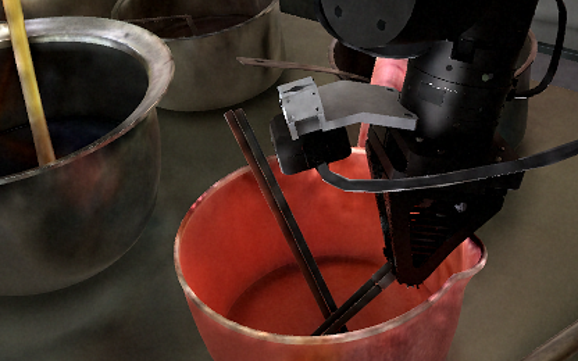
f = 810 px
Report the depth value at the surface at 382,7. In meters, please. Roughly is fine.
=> 0.36m
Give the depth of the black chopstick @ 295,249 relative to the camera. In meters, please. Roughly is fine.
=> 0.54m
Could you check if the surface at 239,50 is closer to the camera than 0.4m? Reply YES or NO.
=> NO
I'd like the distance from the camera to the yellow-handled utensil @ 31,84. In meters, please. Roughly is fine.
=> 0.70m
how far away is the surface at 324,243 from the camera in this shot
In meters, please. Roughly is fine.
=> 0.62m
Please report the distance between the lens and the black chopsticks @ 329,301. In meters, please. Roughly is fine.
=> 0.53m
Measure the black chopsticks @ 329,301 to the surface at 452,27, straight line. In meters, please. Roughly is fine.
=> 0.22m
